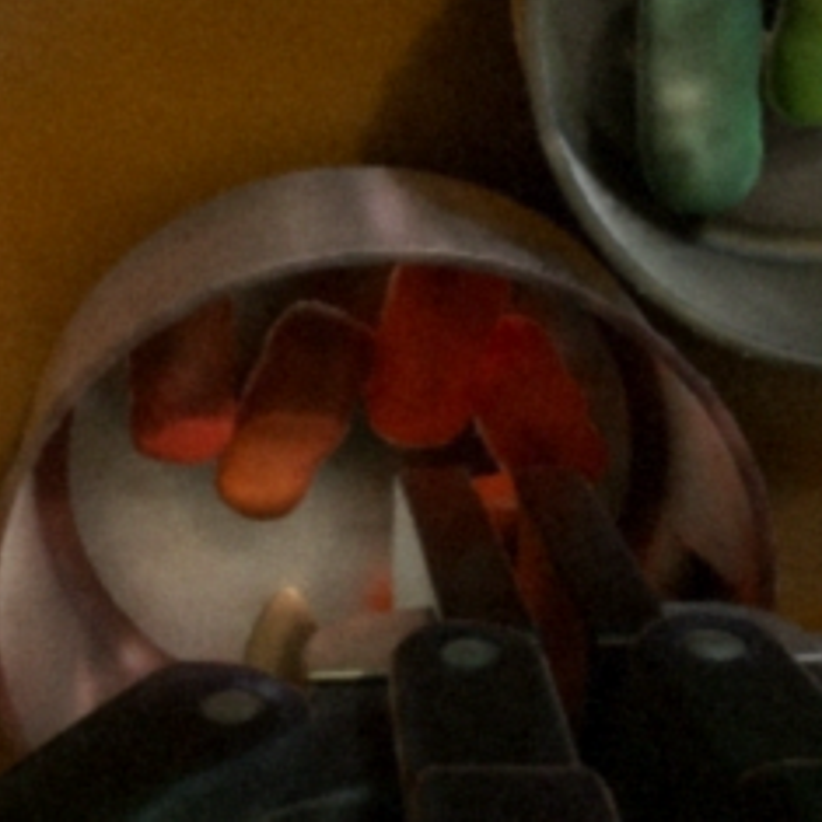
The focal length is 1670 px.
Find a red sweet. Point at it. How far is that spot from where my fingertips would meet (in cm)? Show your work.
Where the fingertips would meet: at (485, 560), depth ~ 17.0 cm
Red sweet: at (529, 390), depth ~ 16.8 cm
Forward = object depth - fingertip depth = 16.8 - 17.0 = -0.2 cm
Right of the fingertips ~ 0.4 cm
Down from the fingertips ~ -1.7 cm
Total distance = sqrt(forward**2 + right**2 + down**2) = sqrt((-0.2)**2 + 0.4**2 + (-1.7)**2) = 1.8 cm
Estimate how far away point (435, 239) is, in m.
0.14
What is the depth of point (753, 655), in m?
0.12
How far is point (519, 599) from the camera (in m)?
0.14
